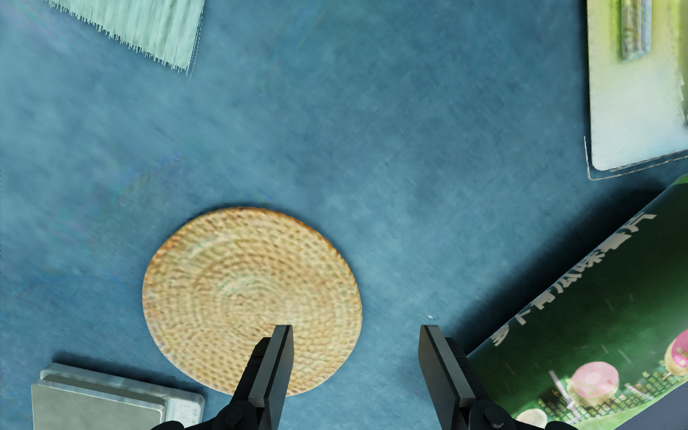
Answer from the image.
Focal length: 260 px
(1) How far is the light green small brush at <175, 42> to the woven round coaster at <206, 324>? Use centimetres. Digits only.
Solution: 18.4
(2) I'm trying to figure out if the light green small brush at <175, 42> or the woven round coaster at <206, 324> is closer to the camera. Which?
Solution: light green small brush
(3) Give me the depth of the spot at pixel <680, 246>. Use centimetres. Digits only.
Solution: 12.9
